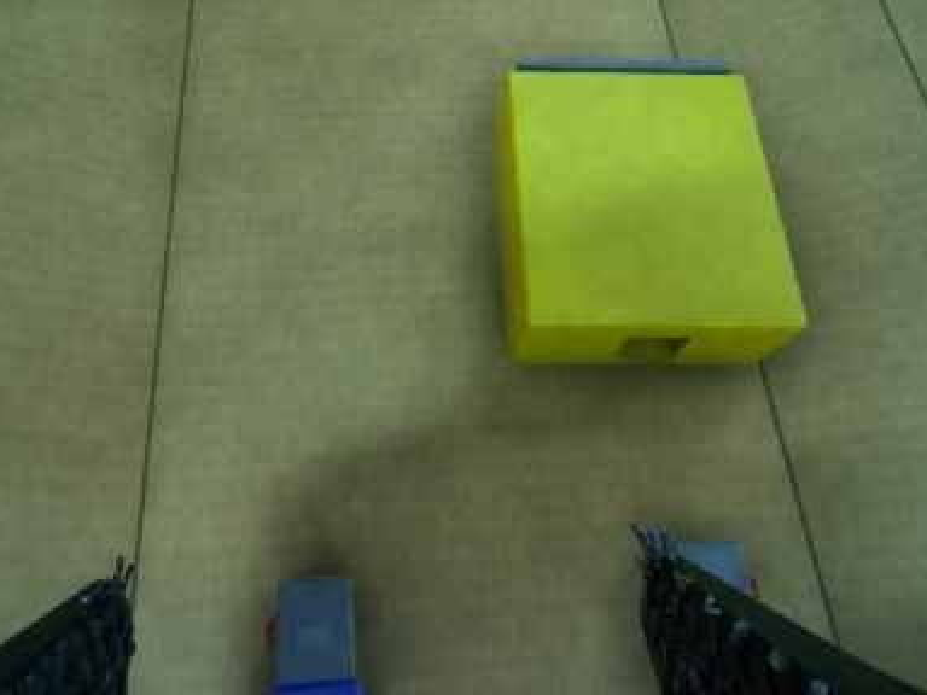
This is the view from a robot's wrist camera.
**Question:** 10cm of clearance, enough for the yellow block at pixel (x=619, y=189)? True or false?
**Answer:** true

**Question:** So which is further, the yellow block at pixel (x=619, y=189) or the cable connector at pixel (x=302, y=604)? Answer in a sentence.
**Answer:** When the yellow block at pixel (x=619, y=189) and the cable connector at pixel (x=302, y=604) are compared by camera distance, the farther is the yellow block.

